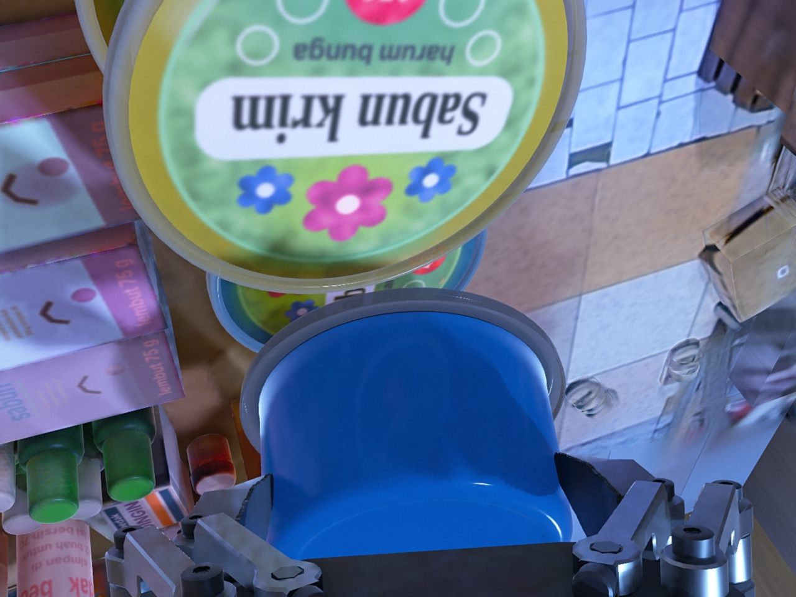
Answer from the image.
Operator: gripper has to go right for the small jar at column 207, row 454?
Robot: nope
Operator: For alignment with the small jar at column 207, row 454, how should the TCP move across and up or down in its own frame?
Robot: left: 110 millimeters, down: 56 millimeters
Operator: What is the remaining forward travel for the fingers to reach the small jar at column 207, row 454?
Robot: 216 millimeters
